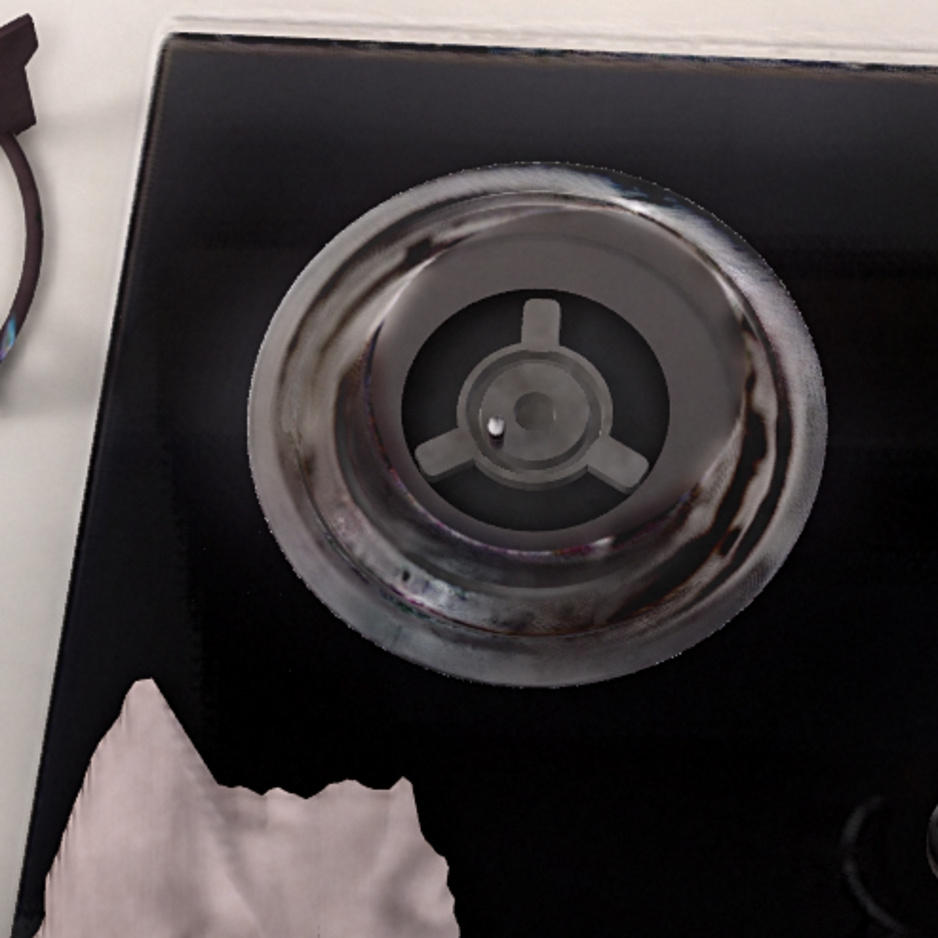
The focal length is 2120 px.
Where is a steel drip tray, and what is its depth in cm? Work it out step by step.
Position in the image: (312, 446)
Opposite edges: (247, 425), (827, 425)
Size in pixels = 827 - 247 = 580 px
Actual size ≈ 21.5 cm
Distance = focal length × actual size / size in pixels = 2120 × 21.5 / 580 = 78.6 cm
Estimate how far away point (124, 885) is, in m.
0.708
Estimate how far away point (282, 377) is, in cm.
79.7
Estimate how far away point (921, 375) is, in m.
0.789
